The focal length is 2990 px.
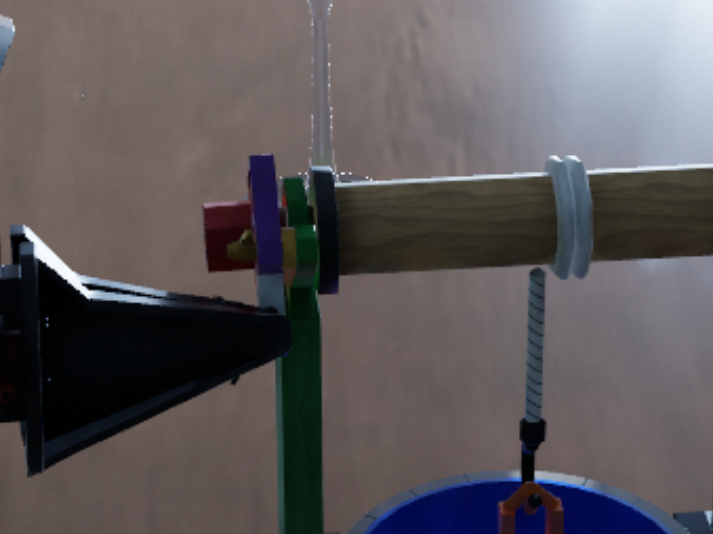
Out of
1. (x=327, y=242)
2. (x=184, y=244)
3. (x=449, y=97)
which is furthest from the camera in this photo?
(x=449, y=97)

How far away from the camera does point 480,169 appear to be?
130.6 cm

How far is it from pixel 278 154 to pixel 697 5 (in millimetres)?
252

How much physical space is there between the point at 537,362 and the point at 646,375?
0.863 feet

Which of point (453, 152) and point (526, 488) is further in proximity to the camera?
point (453, 152)

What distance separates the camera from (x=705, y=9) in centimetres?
144.8

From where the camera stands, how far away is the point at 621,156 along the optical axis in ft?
4.32

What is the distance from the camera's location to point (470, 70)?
1.39m

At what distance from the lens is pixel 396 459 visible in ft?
3.63

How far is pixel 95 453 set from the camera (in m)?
1.11

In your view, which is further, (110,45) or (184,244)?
(110,45)

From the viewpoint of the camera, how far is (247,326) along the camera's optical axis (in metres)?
0.84

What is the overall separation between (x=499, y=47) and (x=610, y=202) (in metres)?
0.54

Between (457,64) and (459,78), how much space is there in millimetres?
16

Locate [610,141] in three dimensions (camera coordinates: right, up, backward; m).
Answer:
(0.113, 0.055, -1.327)

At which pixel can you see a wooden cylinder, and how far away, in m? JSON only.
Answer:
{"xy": [589, 219], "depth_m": 0.876}

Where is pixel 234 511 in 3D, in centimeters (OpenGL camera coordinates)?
(-4.4, -8.8, -107.7)

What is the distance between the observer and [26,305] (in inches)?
31.54
